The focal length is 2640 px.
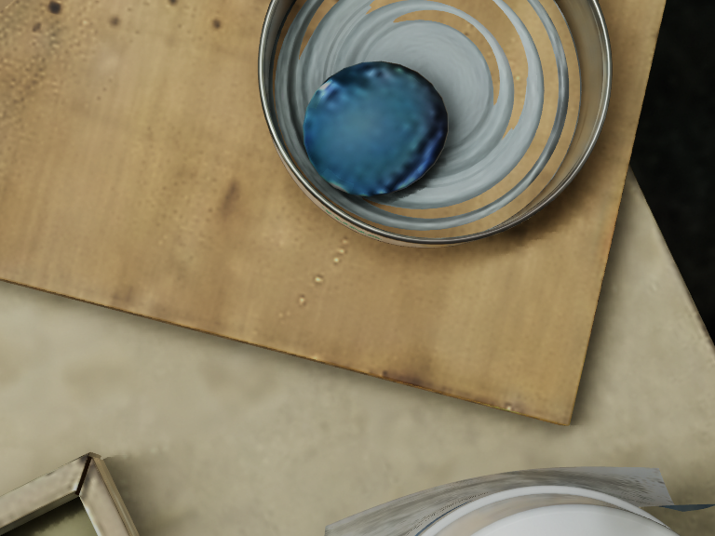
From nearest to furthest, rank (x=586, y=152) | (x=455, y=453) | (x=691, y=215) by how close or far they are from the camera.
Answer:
(x=586, y=152) < (x=455, y=453) < (x=691, y=215)

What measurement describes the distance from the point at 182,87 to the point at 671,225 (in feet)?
3.17

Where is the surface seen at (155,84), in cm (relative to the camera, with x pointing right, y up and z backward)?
(-5.2, 4.7, -67.9)

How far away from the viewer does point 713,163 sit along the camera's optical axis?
1618 mm

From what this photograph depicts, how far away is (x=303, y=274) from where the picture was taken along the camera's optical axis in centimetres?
67.7

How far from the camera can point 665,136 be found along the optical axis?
1.62 meters

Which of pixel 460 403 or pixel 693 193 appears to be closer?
pixel 460 403

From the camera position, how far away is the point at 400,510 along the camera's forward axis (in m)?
0.60

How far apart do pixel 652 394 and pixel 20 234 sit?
0.17 m

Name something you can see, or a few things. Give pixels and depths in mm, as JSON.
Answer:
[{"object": "blue disc", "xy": [354, 141], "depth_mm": 660}, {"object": "round open container", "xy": [427, 47], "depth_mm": 682}]

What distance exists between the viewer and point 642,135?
5.311ft

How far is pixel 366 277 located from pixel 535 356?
0.157ft

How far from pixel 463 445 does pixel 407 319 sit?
40 mm

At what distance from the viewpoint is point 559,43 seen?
0.68m

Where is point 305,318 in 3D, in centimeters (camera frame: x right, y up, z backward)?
(-1.3, -1.3, -67.6)

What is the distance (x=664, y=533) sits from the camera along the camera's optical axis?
1.439 ft

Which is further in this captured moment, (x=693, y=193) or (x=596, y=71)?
(x=693, y=193)

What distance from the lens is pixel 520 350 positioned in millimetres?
678
